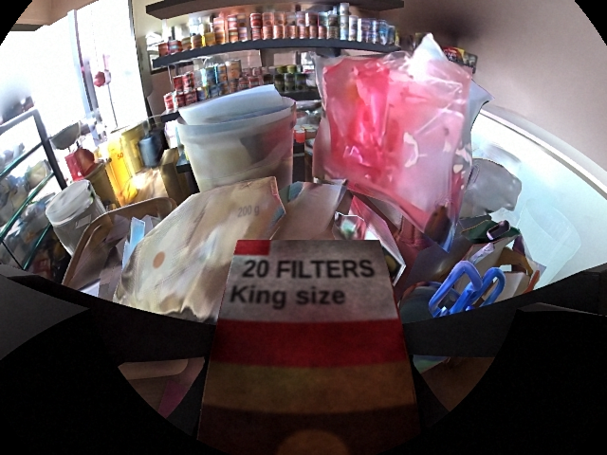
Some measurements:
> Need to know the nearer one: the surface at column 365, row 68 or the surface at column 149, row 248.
surface at column 149, row 248
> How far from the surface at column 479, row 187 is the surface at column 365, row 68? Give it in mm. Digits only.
224
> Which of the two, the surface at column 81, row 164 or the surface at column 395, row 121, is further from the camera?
surface at column 81, row 164
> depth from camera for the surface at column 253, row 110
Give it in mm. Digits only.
304
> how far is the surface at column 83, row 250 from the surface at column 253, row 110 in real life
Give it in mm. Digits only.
324
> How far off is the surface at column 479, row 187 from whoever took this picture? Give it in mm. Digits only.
233
